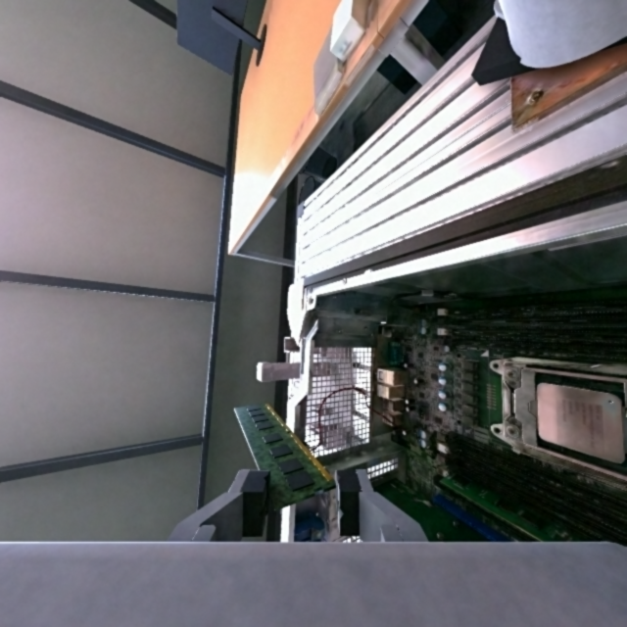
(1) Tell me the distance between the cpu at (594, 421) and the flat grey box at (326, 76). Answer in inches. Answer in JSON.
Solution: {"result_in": 35.0}
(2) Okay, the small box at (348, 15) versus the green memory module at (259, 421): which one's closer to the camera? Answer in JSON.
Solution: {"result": "green memory module"}
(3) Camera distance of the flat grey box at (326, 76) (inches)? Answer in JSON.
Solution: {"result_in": 24.8}
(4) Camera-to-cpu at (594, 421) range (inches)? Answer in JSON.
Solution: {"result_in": 5.9}
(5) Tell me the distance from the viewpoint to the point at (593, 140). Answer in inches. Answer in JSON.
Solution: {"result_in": 7.1}
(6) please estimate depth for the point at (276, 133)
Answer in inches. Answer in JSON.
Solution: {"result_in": 40.9}
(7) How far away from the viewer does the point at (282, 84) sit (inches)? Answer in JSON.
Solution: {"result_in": 40.4}
